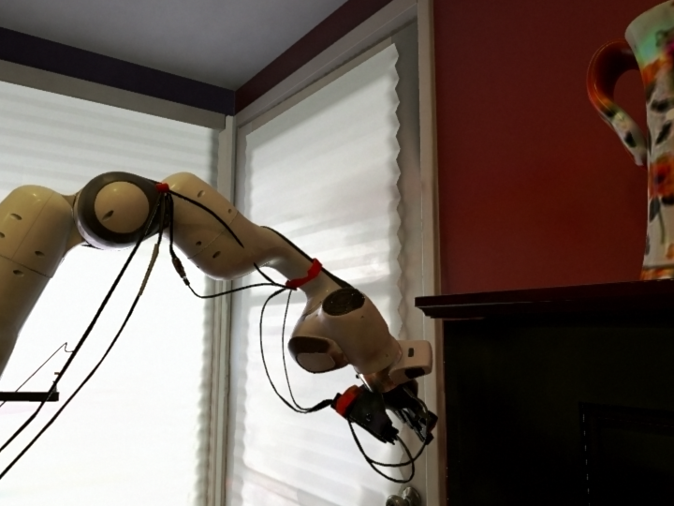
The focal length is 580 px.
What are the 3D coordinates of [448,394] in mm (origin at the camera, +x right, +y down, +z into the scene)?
(124, 156, 641)

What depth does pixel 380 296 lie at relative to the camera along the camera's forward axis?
54.68 inches

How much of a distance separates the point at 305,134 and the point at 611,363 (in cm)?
137.2

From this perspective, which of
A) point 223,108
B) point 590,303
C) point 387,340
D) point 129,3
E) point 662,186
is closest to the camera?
point 590,303

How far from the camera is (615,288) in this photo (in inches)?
18.00

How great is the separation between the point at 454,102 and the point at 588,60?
1.021ft

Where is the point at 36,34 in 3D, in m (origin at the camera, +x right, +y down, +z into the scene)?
(-0.943, -0.687, 1.799)

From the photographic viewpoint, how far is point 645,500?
454 mm

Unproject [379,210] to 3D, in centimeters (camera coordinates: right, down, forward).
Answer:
(10.4, -10.5, 140.7)

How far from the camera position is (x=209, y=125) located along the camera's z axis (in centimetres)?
212.8

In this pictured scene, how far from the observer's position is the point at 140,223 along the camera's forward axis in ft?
2.52

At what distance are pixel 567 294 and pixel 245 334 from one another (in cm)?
156.9

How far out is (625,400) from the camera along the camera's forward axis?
462 mm

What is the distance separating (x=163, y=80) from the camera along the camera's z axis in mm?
2052

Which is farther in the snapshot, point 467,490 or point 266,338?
point 266,338

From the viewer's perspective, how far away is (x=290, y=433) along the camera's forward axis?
1658 millimetres

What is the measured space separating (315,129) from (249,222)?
0.83 meters

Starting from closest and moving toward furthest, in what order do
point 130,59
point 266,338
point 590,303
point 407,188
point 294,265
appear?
point 590,303
point 294,265
point 407,188
point 266,338
point 130,59

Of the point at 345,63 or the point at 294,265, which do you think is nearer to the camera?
the point at 294,265

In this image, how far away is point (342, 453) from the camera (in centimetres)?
144.8

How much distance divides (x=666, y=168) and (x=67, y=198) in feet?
2.51

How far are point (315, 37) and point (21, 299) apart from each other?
127.2 cm

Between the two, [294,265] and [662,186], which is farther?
[294,265]
